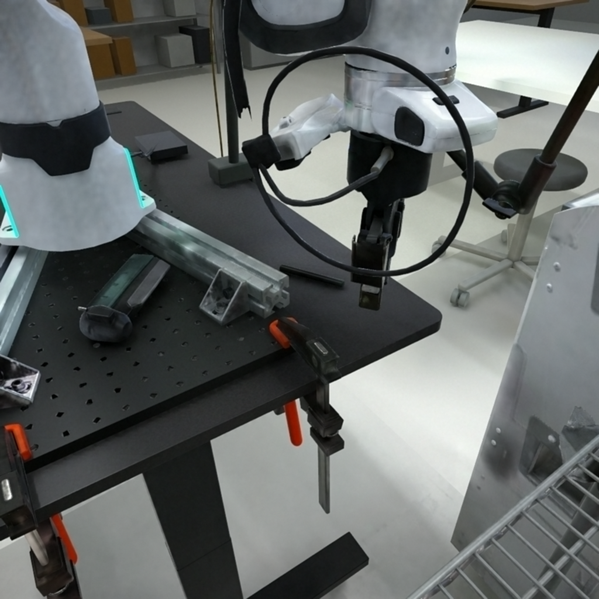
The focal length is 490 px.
**Please give distance of pixel <492, 180> from pixel <294, 50>. Give it in mm. Return JSON.**
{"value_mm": 266}

**In terms of distance to the camera, which is greater: the dark elongated block at <140, 280> or the stool at <515, 247>? Return JSON.**
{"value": "stool"}

**Determine whether the black rod at <291, 269> is located at a distance greater than 300mm from the camera. Return JSON.**
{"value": true}

**What's the distance from my viewpoint to pixel <142, 570>? Give it in mm. Return JSON.**
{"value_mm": 1075}

**the depth at pixel <398, 289>? Give it in mm. Return JSON.**
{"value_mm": 601}

